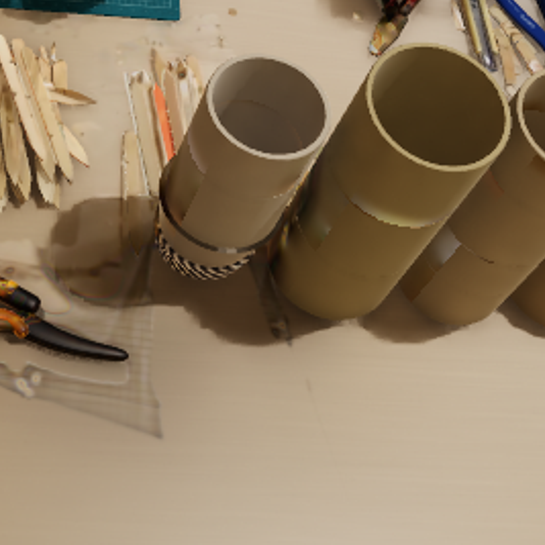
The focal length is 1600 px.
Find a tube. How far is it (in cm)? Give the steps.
Pixel: (235, 176)
Edge pixels: (183, 141), (291, 196)
Span in the image = sqrt((291 - 183)^2 + (196 - 141)^2) = 121 px
Real span ≈ 7.8 cm
Distance from the camera = focal length * real span / span in the image = 1600 * 7.8 / 121 = 103.1 cm
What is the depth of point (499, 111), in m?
0.998
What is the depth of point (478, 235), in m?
1.073
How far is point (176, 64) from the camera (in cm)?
121.1
